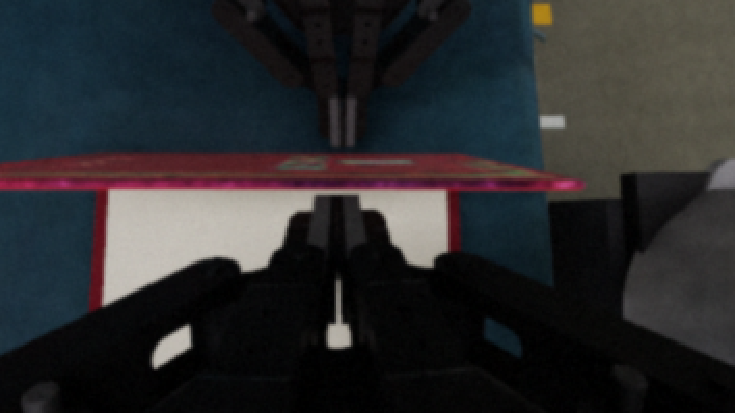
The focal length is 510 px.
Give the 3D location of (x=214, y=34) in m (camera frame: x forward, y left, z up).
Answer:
(0.310, 0.098, 0.111)

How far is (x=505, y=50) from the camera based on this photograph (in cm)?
32.2

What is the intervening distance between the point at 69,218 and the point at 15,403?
0.865ft

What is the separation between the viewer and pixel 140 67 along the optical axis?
1.005ft

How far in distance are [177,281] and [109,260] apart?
0.749ft

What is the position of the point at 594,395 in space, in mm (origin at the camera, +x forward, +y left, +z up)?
(87, -36, -30)

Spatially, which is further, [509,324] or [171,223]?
[171,223]

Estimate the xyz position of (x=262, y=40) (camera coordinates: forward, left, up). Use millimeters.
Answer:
(238, 52, 82)

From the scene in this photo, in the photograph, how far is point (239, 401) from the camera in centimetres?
6.4

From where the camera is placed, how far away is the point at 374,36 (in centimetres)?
23.5

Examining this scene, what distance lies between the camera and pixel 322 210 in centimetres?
14.2

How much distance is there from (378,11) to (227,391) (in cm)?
19.6

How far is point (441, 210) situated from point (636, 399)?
0.237m

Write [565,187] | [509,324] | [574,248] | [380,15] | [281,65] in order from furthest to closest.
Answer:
1. [574,248]
2. [281,65]
3. [380,15]
4. [565,187]
5. [509,324]

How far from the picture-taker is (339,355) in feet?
0.279

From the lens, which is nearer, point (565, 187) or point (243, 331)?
point (243, 331)

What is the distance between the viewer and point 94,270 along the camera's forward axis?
30.0 centimetres

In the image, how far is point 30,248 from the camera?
30.1 centimetres

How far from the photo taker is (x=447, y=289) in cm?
10.8

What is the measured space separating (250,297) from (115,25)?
289 millimetres

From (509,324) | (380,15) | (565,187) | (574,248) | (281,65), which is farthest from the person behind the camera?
(574,248)

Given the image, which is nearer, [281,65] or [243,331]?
[243,331]

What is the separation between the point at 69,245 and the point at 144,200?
0.172 feet
